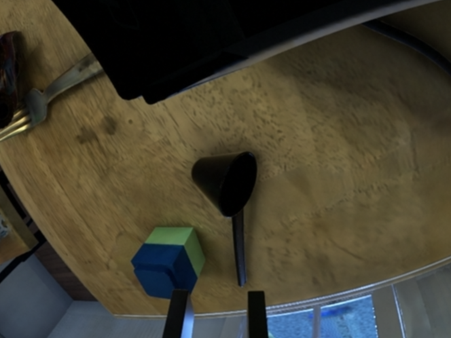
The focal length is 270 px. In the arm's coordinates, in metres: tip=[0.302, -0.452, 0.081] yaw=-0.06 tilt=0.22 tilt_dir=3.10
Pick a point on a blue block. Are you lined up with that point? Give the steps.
Blue block: at (168, 267)
Going straight down, the gripper lands at: (247, 218)
Error right in the image ≈ -0.040 m
Error up in the image ≈ -0.016 m
Image right, in the arm's axes = (cos(yaw), sin(yaw)) = (cos(-0.06), sin(-0.06)) = (0.998, -0.060)
Image up, in the arm's axes = (-sin(yaw), cos(yaw)) = (0.060, 0.998)
Move = error right · image right + error up · image up = -0.040 · (0.998, -0.060) + (-0.016) · (0.060, 0.998) = (-0.041, -0.014) m
Goal = tip + move = (0.302, -0.452) + (-0.041, -0.014) = (0.261, -0.466) m
Length of the move = √((-0.041)² + (-0.014)²) = 0.043 m
Lined up (within 0.02 m)? 0.043 ≥ 0.02, so no
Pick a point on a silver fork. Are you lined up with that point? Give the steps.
Silver fork: at (37, 108)
Going straight down, the gripper lands at: (247, 218)
Error right in the image ≈ -0.169 m
Error up in the image ≈ 0.070 m
Image right, in the arm's axes = (cos(yaw), sin(yaw)) = (cos(-0.06), sin(-0.06)) = (0.998, -0.060)
Image up, in the arm's axes = (-sin(yaw), cos(yaw)) = (0.060, 0.998)
Move = error right · image right + error up · image up = -0.169 · (0.998, -0.060) + 0.070 · (0.060, 0.998) = (-0.164, 0.080) m
Goal = tip + move = (0.302, -0.452) + (-0.164, 0.080) = (0.138, -0.372) m
Length of the move = √((-0.164)² + 0.080²) = 0.182 m
Lined up (within 0.02 m)? 0.182 ≥ 0.02, so no
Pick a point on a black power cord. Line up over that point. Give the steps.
Black power cord: at (371, 24)
Going straight down, the gripper lands at: (247, 218)
Error right in the image ≈ 0.058 m
Error up in the image ≈ 0.118 m
Image right, in the arm's axes = (cos(yaw), sin(yaw)) = (cos(-0.06), sin(-0.06)) = (0.998, -0.060)
Image up, in the arm's axes = (-sin(yaw), cos(yaw)) = (0.060, 0.998)
Move = error right · image right + error up · image up = 0.058 · (0.998, -0.060) + 0.118 · (0.060, 0.998) = (0.065, 0.114) m
Goal = tip + move = (0.302, -0.452) + (0.065, 0.114) = (0.367, -0.338) m
Length of the move = √(0.065² + 0.114²) = 0.131 m
Lined up already (within 0.02 m)? 0.131 ≥ 0.02, so no
